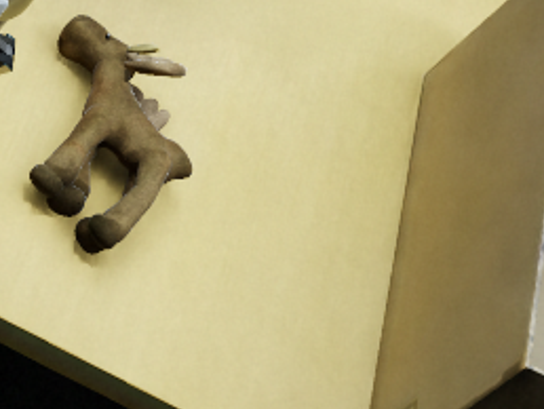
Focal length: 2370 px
What depth would a depth sensor at the camera report for the brown moose @ (133, 127)? -> about 6.8 ft
i need the depth for pixel (247, 93) -> about 7.3 ft
Camera distance of pixel (235, 9)? -> about 7.5 ft
If I'm looking through this camera, how far away is pixel (338, 207)? -> about 7.3 ft
From where this photo was taken, how far away is pixel (268, 369)? -> about 6.9 ft
Give me the depth of pixel (528, 226). -> about 6.5 ft
Check whether the distance from the camera to pixel (45, 154) is below 20 ft. -> yep
